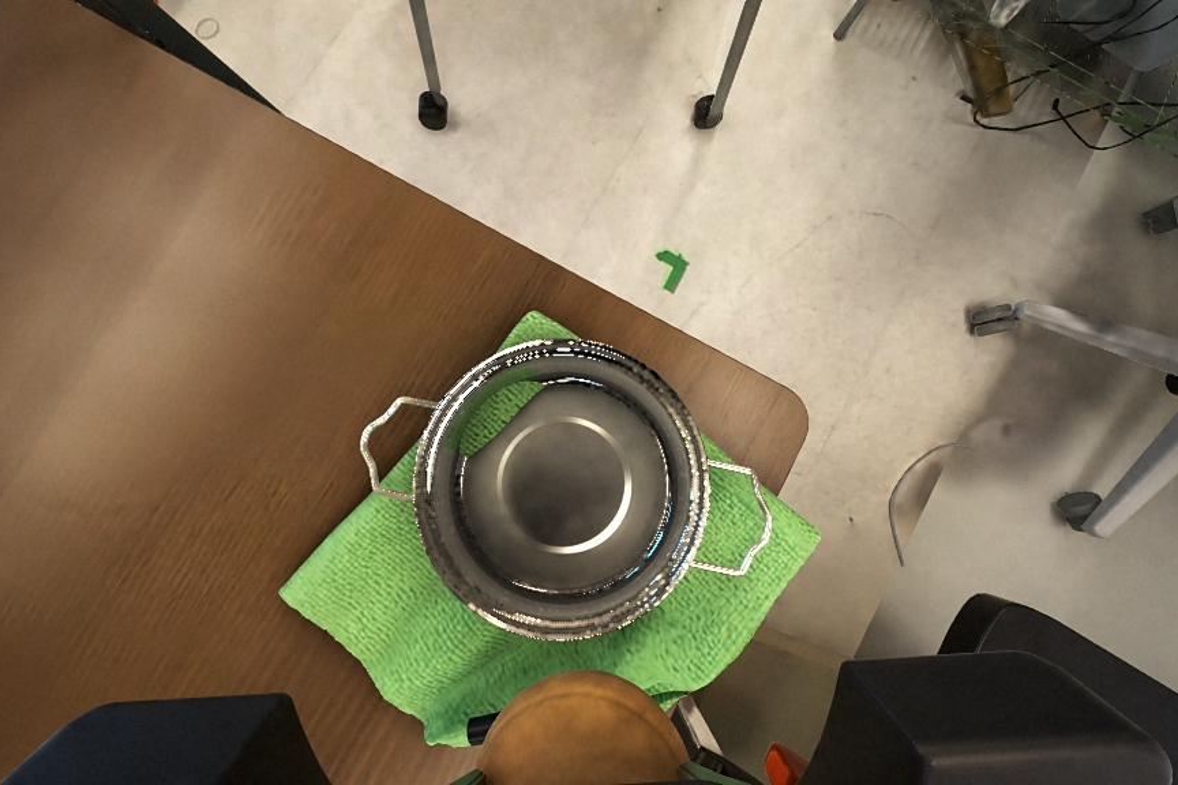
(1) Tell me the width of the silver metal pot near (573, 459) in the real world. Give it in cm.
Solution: Approx. 10.1cm
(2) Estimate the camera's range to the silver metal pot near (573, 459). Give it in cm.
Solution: Approx. 19.5cm
